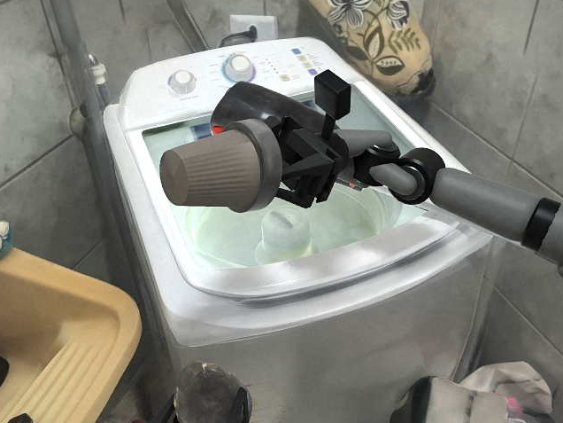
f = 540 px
distance from camera to the vacuum filter seen at (x=198, y=178)	53 cm
the spot at (x=170, y=405) depth estimate	57 cm
the spot at (x=557, y=212) z distance from camera	62 cm
the spot at (x=334, y=95) camera depth	60 cm
